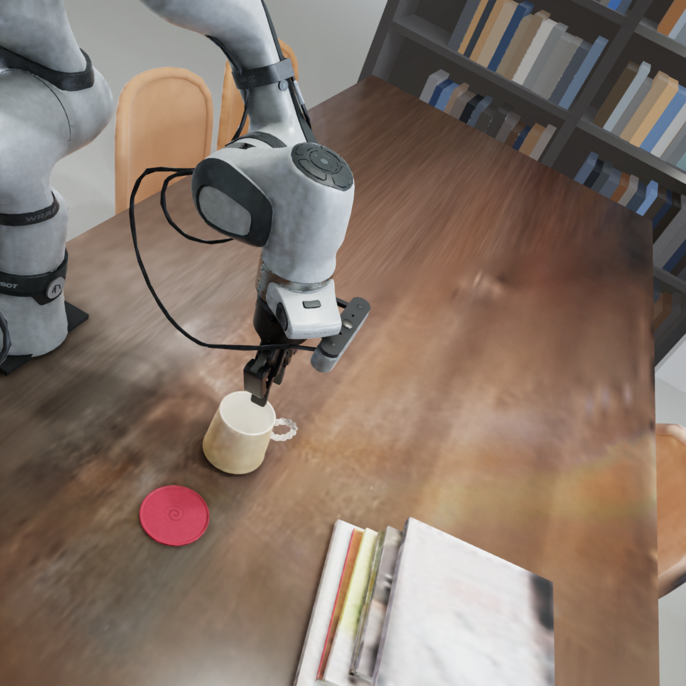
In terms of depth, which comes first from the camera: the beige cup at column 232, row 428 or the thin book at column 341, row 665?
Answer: The thin book, I think.
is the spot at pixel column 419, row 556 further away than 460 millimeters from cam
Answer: Yes
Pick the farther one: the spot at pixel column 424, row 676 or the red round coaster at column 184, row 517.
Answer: That's the red round coaster at column 184, row 517.
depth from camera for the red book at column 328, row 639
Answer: That's 776 millimeters.
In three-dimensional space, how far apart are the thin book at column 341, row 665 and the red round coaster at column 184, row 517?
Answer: 266 millimeters
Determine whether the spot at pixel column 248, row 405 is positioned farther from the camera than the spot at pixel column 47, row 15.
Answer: Yes
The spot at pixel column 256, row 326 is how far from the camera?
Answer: Approximately 815 millimeters.
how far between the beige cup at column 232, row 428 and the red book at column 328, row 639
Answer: It's about 286 millimeters.
